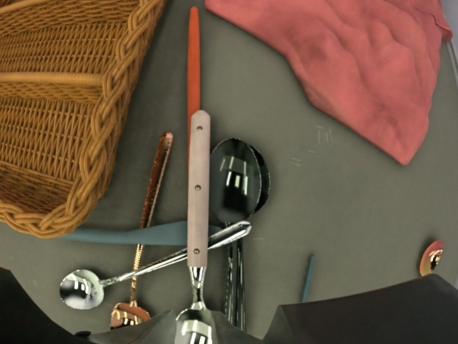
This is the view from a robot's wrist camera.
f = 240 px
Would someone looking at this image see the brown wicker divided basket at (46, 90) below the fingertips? No
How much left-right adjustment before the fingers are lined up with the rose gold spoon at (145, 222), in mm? Left 37 millimeters
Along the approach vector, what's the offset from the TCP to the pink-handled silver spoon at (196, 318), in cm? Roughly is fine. ~3 centimeters
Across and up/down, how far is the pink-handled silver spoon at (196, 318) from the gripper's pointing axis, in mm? Left 2 millimeters, down 50 millimeters
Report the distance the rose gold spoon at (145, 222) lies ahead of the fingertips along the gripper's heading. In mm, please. ~63 millimeters
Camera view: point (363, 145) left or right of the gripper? Right
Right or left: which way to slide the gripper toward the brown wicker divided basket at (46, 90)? Left
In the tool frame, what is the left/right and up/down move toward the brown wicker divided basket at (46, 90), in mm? Left 125 millimeters, up 113 millimeters
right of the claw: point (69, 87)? No
